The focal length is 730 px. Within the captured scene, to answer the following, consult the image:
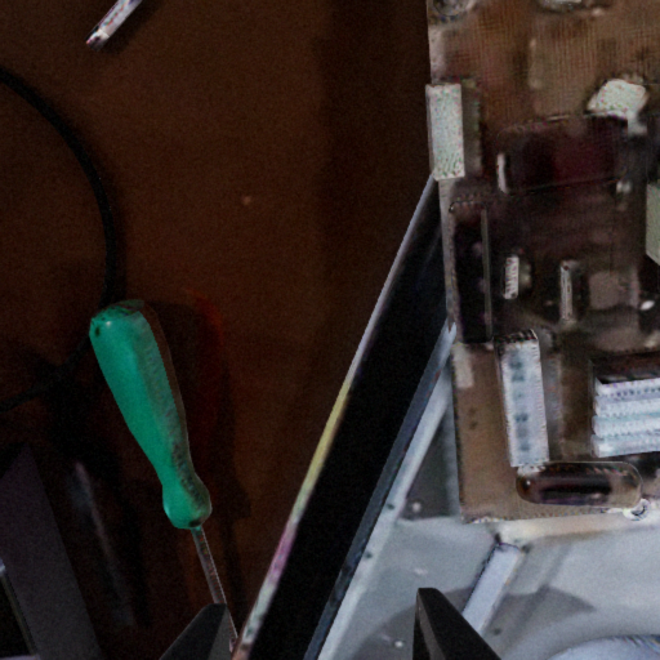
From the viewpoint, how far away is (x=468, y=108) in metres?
0.183

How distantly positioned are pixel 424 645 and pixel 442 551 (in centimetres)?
14.6

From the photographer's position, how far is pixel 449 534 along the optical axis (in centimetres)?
23.6

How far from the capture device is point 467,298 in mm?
200

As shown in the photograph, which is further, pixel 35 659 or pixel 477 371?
pixel 35 659

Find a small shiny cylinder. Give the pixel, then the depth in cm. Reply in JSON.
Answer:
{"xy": [97, 36], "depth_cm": 19.6}

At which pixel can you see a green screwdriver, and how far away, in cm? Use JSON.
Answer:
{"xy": [155, 387], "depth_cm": 22.2}

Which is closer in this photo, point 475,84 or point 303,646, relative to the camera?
point 475,84

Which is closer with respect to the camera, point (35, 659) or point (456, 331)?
point (456, 331)

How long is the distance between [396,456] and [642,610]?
0.107m

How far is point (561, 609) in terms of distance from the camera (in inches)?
9.77

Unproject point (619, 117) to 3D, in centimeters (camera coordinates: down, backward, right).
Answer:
(-5.2, -18.1, 7.1)

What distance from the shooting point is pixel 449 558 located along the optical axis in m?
0.240

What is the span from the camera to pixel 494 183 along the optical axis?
0.623 ft

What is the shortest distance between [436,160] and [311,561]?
136mm

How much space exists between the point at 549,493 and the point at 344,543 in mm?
72

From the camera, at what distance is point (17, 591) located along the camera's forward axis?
0.227m

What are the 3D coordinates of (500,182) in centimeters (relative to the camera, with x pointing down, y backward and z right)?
(-3.8, -18.8, 4.4)

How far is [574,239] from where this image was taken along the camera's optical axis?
0.196 meters
